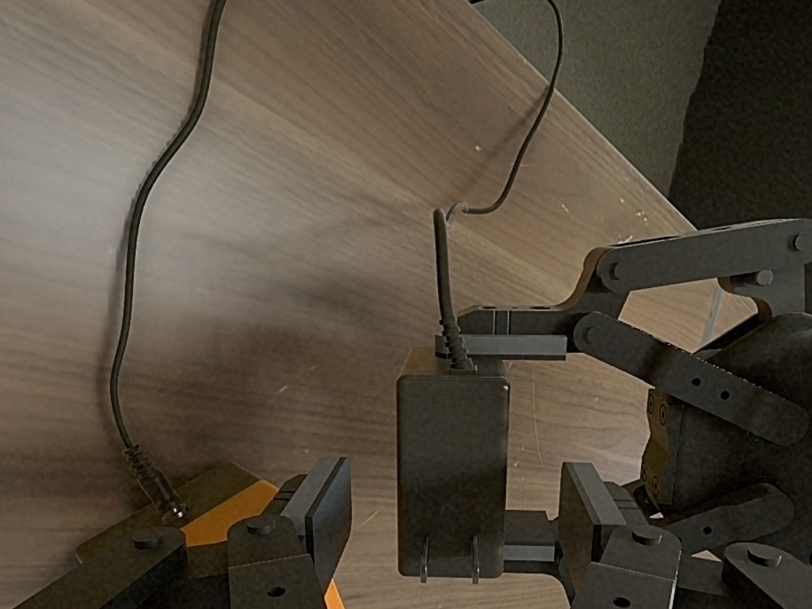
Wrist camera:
The separation between the fingertips and the spot at <255, 17> measures 22.2cm.
Lining the jaws up with the spot at <426, 82> requires a translation of 1.9cm to the left and 14.1cm up.
Relative to the jaws, the side-to-side position of the spot at <582, 457> is 9.8cm to the right.
Along where the gripper points, the separation between its tips and the spot at <582, 457> is 32.3cm.
In the gripper's forward direction, the gap from the tips to the spot at <426, 82> measures 20.4cm.
